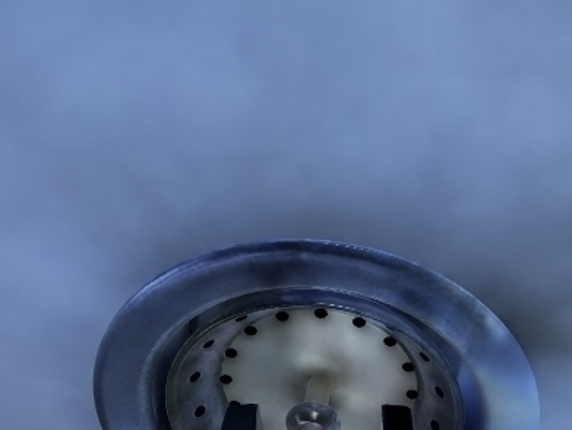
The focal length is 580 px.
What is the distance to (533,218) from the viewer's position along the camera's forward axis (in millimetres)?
110

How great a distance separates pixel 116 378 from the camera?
15.0 centimetres

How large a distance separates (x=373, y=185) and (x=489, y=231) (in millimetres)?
26

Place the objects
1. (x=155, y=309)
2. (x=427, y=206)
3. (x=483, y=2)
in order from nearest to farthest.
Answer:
(x=483, y=2) < (x=427, y=206) < (x=155, y=309)

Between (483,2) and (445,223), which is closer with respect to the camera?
(483,2)

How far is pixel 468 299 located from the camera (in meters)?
0.12

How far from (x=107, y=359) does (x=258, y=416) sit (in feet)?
0.14

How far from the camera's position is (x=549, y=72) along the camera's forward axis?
9.4cm

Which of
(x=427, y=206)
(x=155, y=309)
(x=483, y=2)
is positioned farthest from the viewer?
(x=155, y=309)

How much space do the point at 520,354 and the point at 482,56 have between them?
0.07m

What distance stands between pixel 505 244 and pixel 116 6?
0.08m

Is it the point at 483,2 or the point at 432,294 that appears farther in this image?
the point at 432,294

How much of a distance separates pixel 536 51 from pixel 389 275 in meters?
0.05

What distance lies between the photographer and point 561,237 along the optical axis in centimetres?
11.1

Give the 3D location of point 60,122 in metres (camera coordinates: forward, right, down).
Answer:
(0.115, -0.042, -0.017)

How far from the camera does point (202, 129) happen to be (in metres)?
0.11

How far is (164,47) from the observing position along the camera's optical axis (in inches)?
4.10

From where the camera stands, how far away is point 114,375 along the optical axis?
0.489 feet

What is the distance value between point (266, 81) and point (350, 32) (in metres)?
0.02

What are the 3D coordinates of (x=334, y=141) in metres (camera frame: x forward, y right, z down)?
(0.109, 0.009, -0.014)

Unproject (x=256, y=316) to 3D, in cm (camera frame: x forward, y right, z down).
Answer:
(15.2, -0.7, 2.6)

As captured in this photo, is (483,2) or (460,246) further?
(460,246)

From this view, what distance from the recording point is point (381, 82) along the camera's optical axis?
3.98 inches
